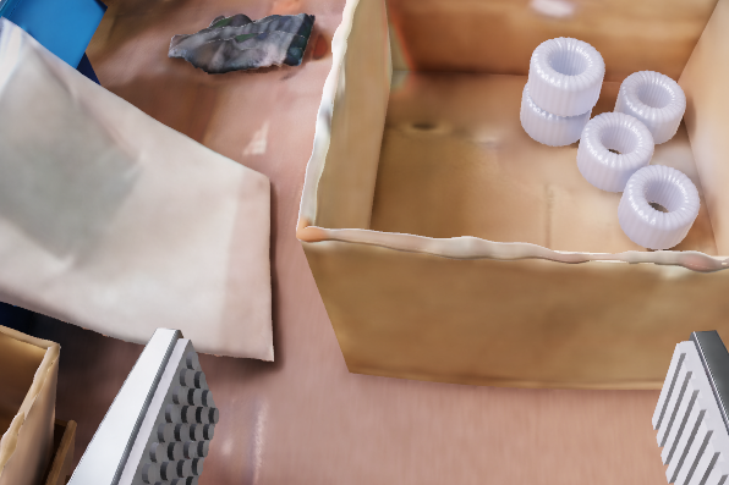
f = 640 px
estimated 3D distance, the white ribbed ring @ (580, 70) to the white bag @ (169, 227) - 14.5 in
gripper opening for the white ribbed ring @ (580, 70) - 2.5 in
farther item, the white ribbed ring @ (580, 70) vs the white bag @ (169, 227) - The white ribbed ring
